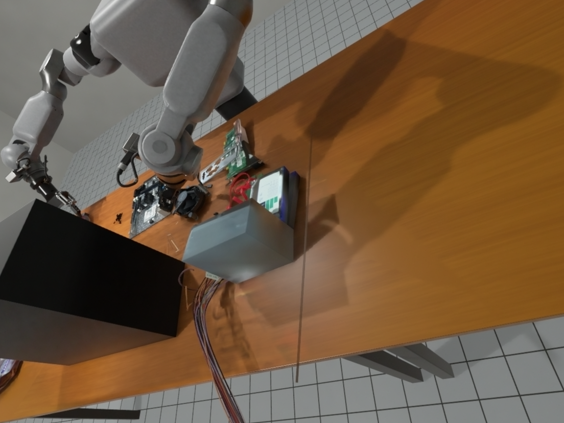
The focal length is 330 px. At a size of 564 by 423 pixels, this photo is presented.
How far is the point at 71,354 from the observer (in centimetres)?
80.1

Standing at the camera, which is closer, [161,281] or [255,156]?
[161,281]

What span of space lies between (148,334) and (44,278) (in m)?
0.23

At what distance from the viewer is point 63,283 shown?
58.6 centimetres

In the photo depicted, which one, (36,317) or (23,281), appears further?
(36,317)

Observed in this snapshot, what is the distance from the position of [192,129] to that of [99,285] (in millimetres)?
343

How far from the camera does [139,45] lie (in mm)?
905

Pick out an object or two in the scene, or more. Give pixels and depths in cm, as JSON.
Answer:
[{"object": "hard drive", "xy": [292, 192], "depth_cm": 71.4}, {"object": "black computer case", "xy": [130, 298], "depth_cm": 67.9}, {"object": "grey power supply", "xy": [235, 247], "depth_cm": 57.5}, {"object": "green graphics card", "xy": [243, 164], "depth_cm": 86.2}]

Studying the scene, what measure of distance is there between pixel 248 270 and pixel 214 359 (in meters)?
0.17

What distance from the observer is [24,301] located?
20.77 inches

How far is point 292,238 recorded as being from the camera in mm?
675

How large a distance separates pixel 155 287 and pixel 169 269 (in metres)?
0.06

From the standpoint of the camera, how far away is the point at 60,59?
3.925 feet

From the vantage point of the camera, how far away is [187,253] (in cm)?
59.7

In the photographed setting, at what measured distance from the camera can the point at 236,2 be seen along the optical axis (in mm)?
548

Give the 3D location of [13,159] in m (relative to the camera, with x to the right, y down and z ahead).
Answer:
(-0.912, -0.174, 1.165)

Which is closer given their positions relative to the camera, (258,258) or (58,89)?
(258,258)

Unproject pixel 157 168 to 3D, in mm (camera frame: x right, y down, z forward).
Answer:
(-216, -75, 587)
